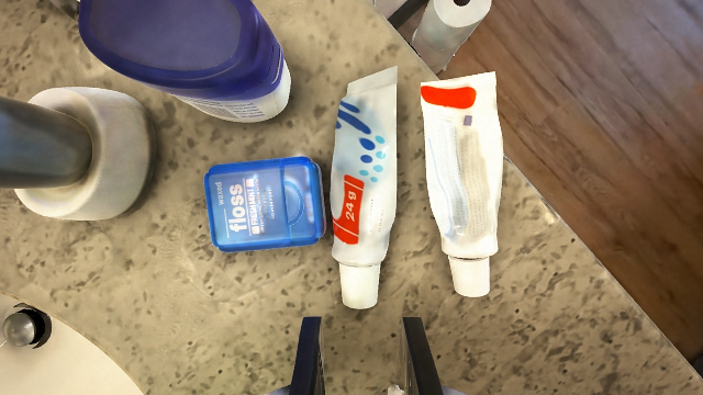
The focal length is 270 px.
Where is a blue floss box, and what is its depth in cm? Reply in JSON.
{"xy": [267, 201], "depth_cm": 12.1}
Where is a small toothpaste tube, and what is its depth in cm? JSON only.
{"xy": [359, 225], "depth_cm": 11.8}
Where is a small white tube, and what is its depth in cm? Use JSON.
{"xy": [465, 103], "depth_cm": 12.8}
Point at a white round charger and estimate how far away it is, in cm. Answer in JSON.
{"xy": [127, 160], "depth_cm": 12.2}
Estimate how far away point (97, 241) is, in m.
0.140
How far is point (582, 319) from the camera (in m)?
0.140
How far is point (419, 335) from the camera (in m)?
0.094
